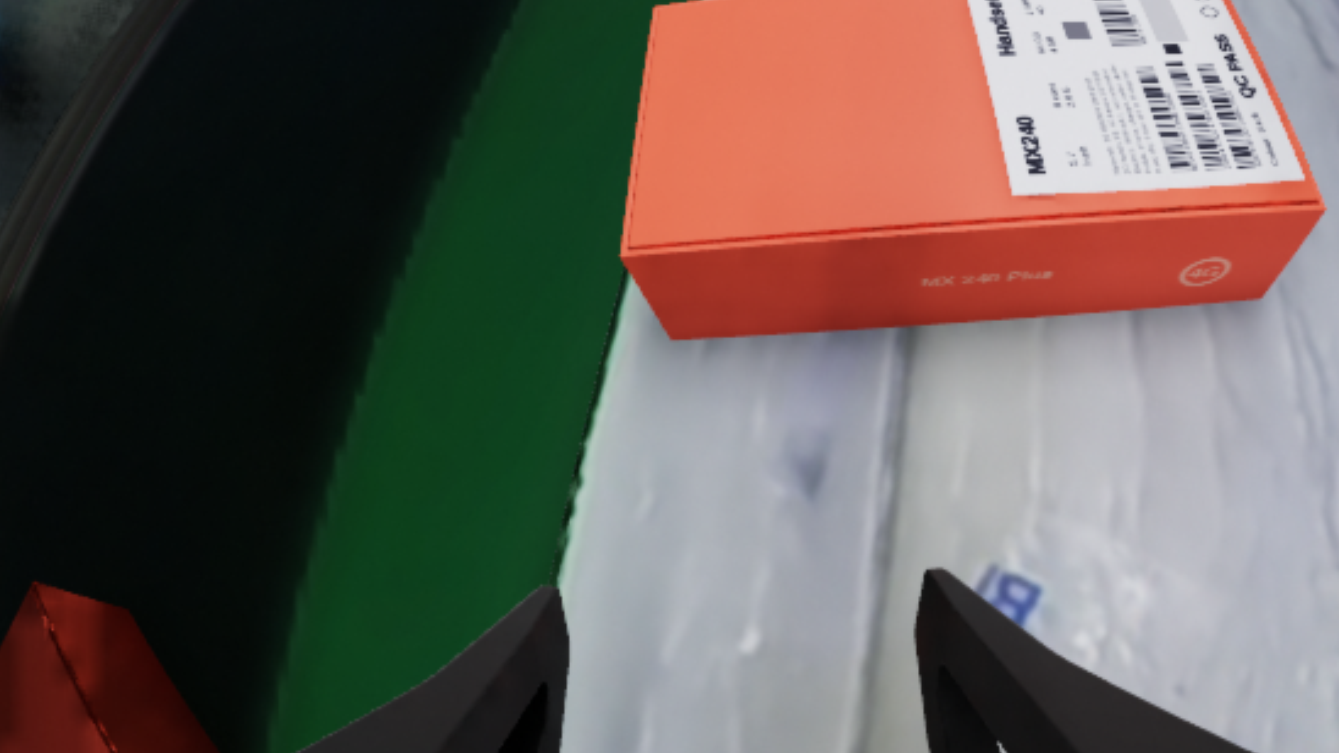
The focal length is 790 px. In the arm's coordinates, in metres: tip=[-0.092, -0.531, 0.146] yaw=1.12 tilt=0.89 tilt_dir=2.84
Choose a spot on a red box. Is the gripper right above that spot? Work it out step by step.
Red box: pixel (98, 649)
Spot straight below the gripper: (802, 642)
Error right in the image ≈ -0.238 m
Error up in the image ≈ -0.027 m
Image right, in the arm's axes = (cos(yaw), sin(yaw)) = (cos(1.12), sin(1.12)) = (0.436, 0.900)
Image up, in the arm's axes = (-sin(yaw), cos(yaw)) = (-0.900, 0.436)
Move = error right * image right + error up * image up = -0.238 * (0.436, 0.900) + (-0.027) * (-0.900, 0.436) = (-0.079, -0.226) m
New position = tip + move = (-0.092, -0.531) + (-0.079, -0.226) = (-0.171, -0.757) m
Length of the move = sqrt((-0.079)^2 + (-0.226)^2) = 0.239 m
Lined up (within 0.02 m)? 0.239 >= 0.02, so no
